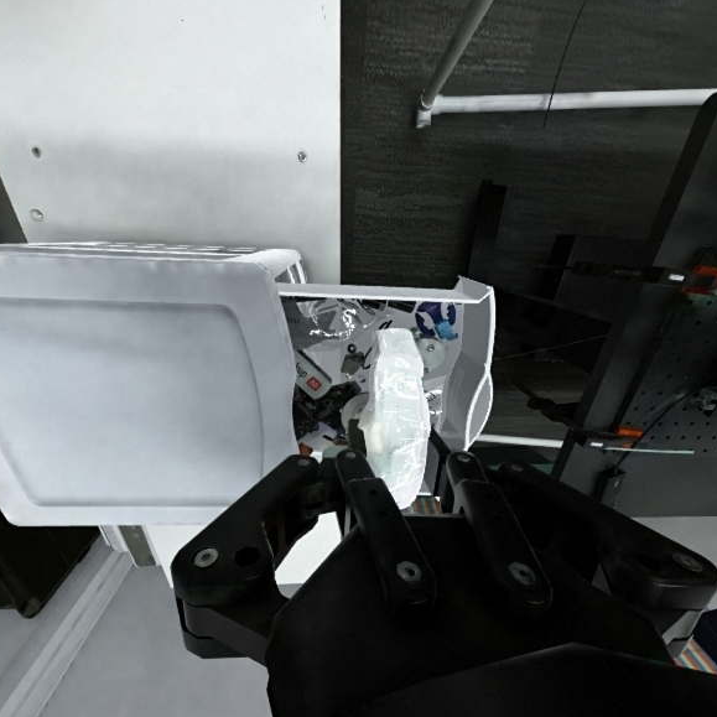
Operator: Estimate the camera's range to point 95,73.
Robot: Looks like 26.1 cm.
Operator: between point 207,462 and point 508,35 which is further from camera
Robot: point 508,35
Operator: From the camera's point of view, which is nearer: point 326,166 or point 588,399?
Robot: Point 326,166, I think.
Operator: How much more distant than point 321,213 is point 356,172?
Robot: It's 70.1 cm farther away.
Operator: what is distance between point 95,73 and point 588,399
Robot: About 66.0 cm.
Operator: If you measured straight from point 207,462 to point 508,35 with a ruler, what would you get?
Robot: About 126.6 cm.
